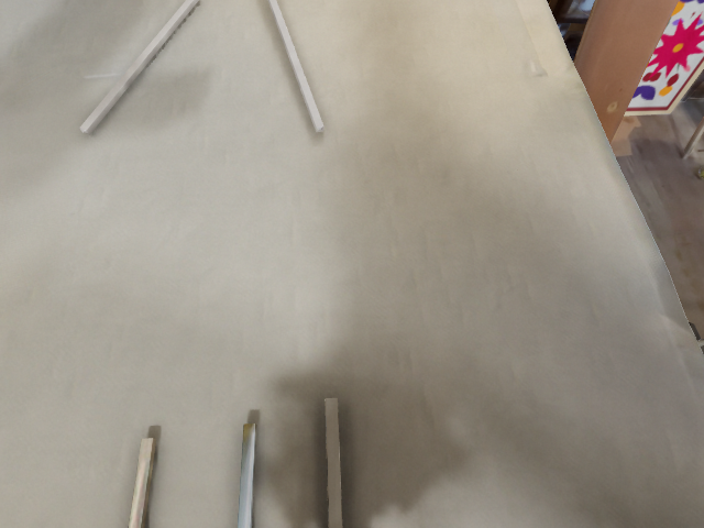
1. At what distance from the camera does the thin beige strip seen at (146,453) appear? In cm, please.
Its depth is about 19.7 cm.
2. Report the point-to-point distance between the thin beige strip seen at (146,453) and point (616,114). In cm, please.
Roughly 141.9 cm.
3. Does point (681,36) lie farther from the camera than point (591,52)?
yes
